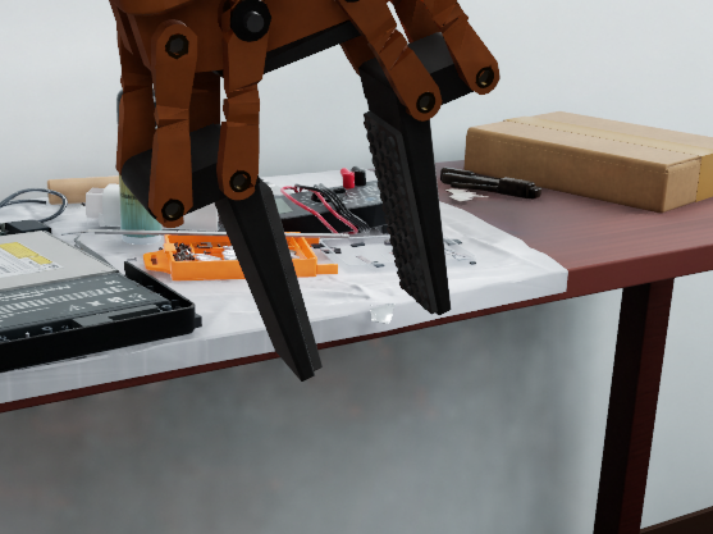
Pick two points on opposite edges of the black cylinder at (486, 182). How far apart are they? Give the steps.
Actual span ≈ 11.6 cm
Endpoints: (440, 175), (541, 192)
Span in pixels = √((541 - 440)² + (192 - 175)²) = 102 px
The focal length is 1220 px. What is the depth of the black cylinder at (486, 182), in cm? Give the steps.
Depth = focal length × actual span / span in pixels = 1220 × 11.6 / 102 = 138.7 cm
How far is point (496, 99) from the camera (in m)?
1.539
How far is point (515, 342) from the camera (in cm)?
169.8
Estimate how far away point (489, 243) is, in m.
1.125
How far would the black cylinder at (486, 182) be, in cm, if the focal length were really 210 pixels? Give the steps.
Depth = focal length × actual span / span in pixels = 210 × 11.6 / 102 = 23.9 cm
